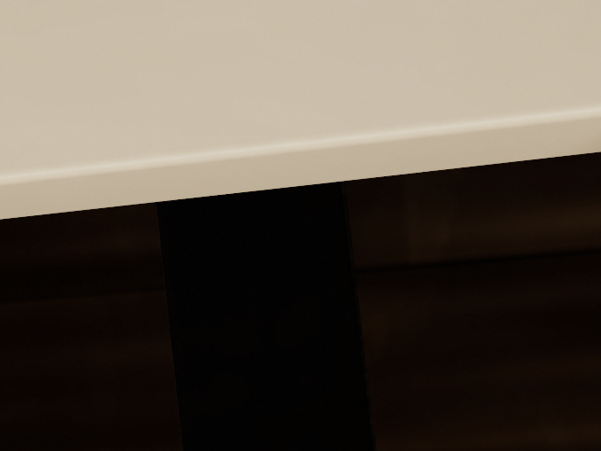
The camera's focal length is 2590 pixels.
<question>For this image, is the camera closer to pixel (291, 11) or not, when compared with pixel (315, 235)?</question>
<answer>yep</answer>
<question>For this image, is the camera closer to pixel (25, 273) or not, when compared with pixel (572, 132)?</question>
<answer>nope</answer>
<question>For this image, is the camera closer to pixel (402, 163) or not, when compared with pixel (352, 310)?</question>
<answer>yep</answer>
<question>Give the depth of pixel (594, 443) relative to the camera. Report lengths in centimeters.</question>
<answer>126.7 cm</answer>
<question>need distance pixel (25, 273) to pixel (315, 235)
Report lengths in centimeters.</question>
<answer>20.5 cm</answer>
